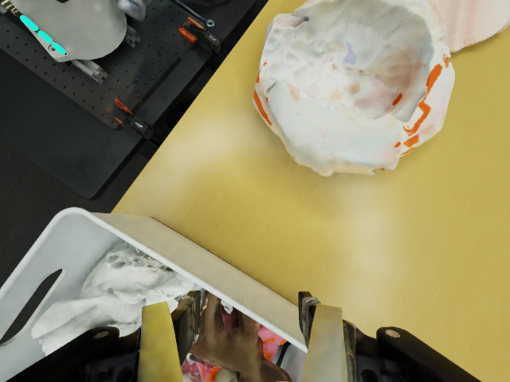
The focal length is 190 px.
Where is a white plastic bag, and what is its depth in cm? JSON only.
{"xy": [324, 114], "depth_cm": 26.1}
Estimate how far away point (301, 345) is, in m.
0.20
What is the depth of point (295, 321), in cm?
26.3
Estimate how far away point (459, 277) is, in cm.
36.9
